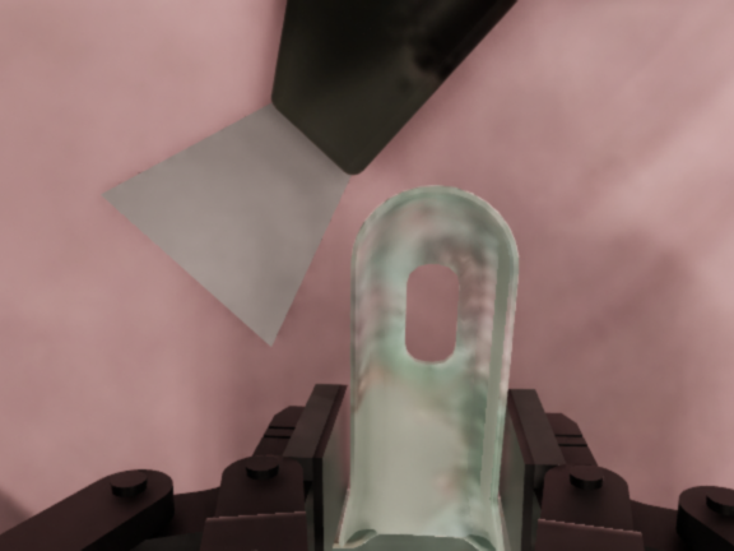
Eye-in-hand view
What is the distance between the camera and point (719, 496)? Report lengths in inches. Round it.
4 in.
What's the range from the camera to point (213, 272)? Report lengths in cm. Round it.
23 cm.
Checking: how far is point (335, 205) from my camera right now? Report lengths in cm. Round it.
23 cm.
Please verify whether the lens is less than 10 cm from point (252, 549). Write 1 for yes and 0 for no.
1
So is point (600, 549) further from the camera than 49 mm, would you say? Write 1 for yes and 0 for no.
1
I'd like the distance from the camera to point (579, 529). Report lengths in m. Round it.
0.09 m.
